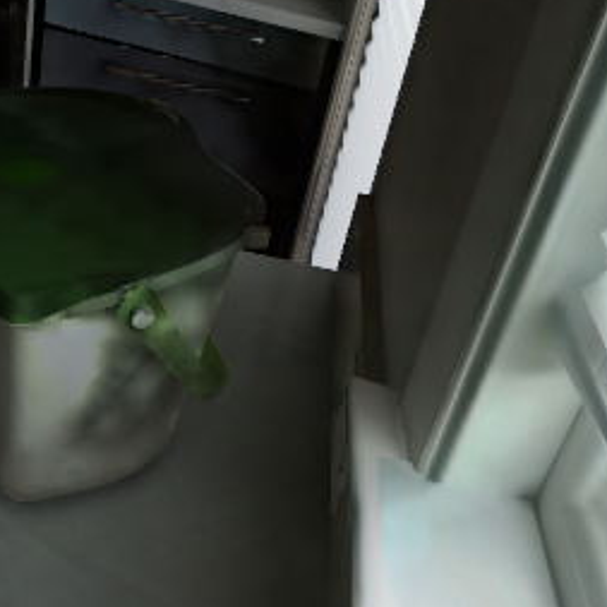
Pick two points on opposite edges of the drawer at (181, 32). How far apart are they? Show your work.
Physical size ≈ 12.4 cm
Edges: (176, 54), (189, 4)
Size in the image = √((189 - 176)² + (54 - 4)²) = 52 px
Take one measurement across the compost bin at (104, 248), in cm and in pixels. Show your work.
Physical size ≈ 30.7 cm
Edges: (47, 86), (151, 457)
Size in the image = √((151 - 47)² + (457 - 86)²) = 385 px
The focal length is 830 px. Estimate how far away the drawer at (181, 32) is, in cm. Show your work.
Depth = focal length × physical size / size in the image = 830 × 12.4 / 52 = 197.9 cm
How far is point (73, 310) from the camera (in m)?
0.490
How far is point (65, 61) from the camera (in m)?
1.972
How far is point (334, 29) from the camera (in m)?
1.967
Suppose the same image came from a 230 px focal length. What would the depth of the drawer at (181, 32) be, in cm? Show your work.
Depth = focal length × physical size / size in the image = 230 × 12.4 / 52 = 54.8 cm
